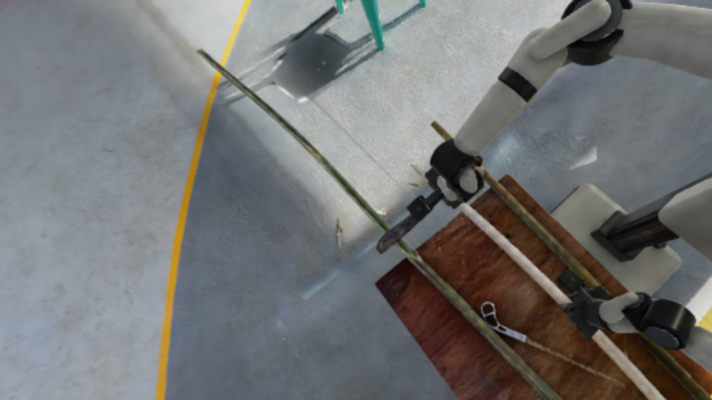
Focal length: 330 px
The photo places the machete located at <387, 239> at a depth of 0.86 metres.
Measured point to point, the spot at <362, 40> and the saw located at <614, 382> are 2.06 metres apart.
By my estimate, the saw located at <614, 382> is 0.70 metres from the camera.
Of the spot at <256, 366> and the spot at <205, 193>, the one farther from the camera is the spot at <205, 193>.
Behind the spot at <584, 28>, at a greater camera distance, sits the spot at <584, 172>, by 1.08 metres.
